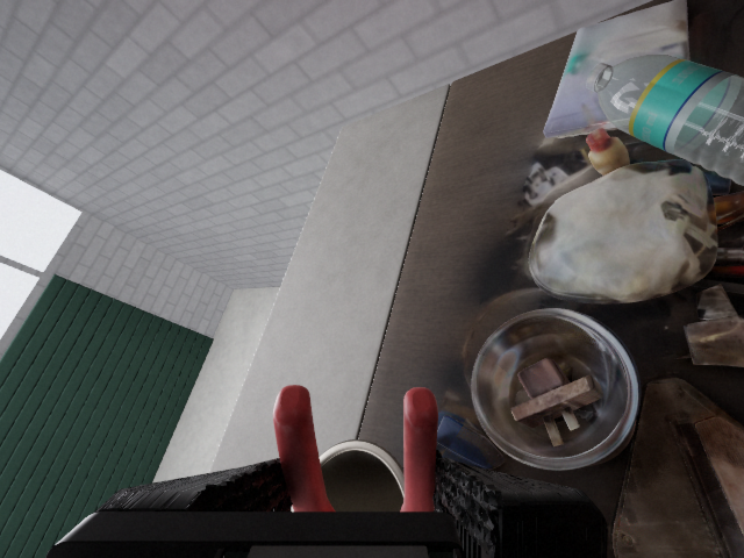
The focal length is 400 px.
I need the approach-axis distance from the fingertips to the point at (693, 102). The point at (693, 102) is 23.6 centimeters ahead.
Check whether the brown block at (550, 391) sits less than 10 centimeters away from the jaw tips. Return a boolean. False
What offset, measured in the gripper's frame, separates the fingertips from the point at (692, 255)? That's 29.1 centimeters to the right, 8.7 centimeters up and 21.6 centimeters forward.
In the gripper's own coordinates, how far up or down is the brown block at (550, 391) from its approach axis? The TCP, moving up or down in gripper coordinates to center on the brown block at (550, 391), needs to go 3.4 centimeters down.
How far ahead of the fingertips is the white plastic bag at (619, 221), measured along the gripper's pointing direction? Still 23.8 centimeters.
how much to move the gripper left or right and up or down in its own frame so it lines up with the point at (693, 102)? The alignment correction needed for the point at (693, 102) in gripper coordinates is 30.3 centimeters to the right and 23.1 centimeters up.
